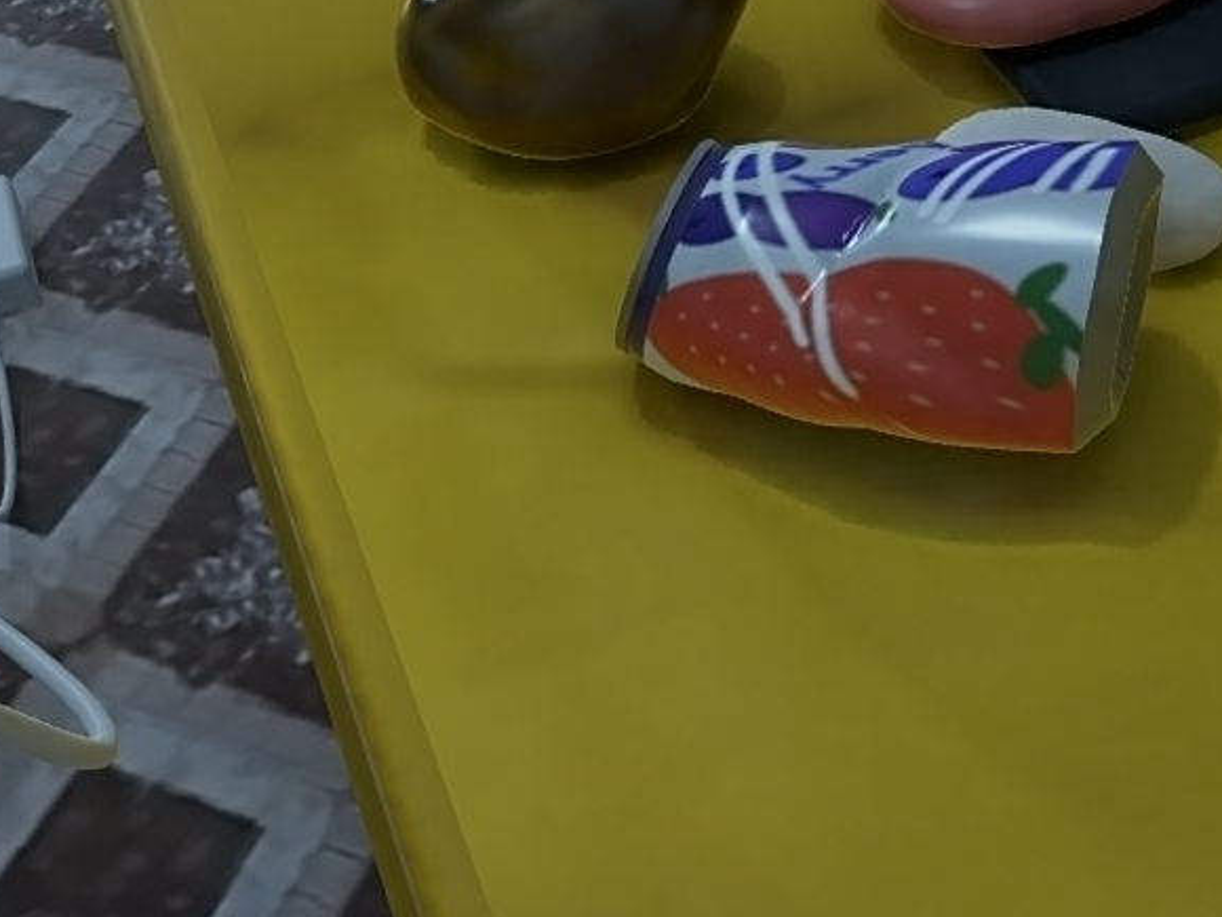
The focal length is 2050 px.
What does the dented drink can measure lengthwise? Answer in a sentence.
Taking its longest dimension, the dented drink can measures about 11.7 centimeters.
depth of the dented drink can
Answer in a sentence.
Along the camera's viewing axis, the dented drink can is 43.8 centimeters out.
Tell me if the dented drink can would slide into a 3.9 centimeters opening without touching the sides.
No.
